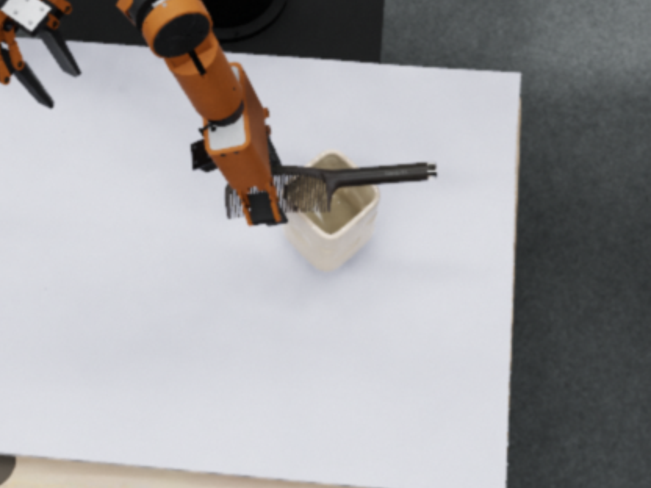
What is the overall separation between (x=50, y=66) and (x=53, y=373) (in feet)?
1.239

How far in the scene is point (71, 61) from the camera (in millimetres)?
1071

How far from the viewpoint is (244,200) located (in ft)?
3.465

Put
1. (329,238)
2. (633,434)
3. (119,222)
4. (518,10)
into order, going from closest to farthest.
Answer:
(329,238) → (119,222) → (633,434) → (518,10)

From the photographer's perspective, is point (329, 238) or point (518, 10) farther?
point (518, 10)

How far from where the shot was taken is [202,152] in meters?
1.042

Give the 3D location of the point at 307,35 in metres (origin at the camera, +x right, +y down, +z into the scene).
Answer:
(-0.027, -0.299, 1.627)

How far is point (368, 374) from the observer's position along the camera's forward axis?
120.9 cm

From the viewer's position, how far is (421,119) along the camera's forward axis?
1318mm

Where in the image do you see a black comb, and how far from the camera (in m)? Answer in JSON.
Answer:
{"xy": [359, 177], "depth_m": 1.139}

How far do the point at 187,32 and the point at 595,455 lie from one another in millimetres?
1233

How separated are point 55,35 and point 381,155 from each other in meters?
0.420

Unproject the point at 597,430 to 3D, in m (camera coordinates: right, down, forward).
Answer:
(0.442, 0.305, 1.841)

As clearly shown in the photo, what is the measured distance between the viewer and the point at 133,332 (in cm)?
121.8

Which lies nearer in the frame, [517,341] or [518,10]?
[517,341]

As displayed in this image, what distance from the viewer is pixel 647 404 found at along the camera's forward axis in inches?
73.22

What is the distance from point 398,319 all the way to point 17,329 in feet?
1.375

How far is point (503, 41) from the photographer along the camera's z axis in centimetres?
209.6
